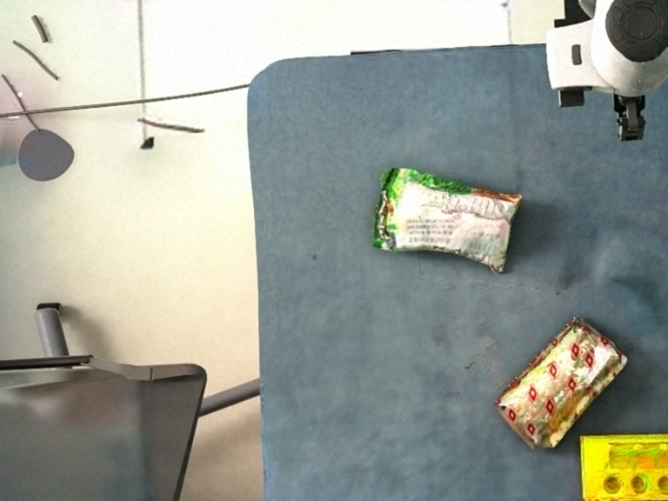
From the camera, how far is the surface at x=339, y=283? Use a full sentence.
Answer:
The distance from the camera to the surface at x=339, y=283 comes out to 2.86 m.
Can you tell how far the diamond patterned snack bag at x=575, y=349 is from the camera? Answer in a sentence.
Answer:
Judging by eye, the diamond patterned snack bag at x=575, y=349 is 2.78 m from the camera.
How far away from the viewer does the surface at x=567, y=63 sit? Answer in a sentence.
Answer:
Measured from the camera, the surface at x=567, y=63 is 2.35 m away.
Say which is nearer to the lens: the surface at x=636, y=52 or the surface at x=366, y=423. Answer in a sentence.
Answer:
Looking at the surface at x=636, y=52 and the surface at x=366, y=423, what sits nearer the lens is the surface at x=636, y=52.
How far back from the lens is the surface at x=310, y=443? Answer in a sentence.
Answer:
The estimated depth of the surface at x=310, y=443 from the camera is 2.85 m.
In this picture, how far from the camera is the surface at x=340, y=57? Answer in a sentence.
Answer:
From the lens, the surface at x=340, y=57 is about 2.90 m away.
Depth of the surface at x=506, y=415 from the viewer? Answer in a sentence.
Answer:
The distance from the camera to the surface at x=506, y=415 is 2.80 m.
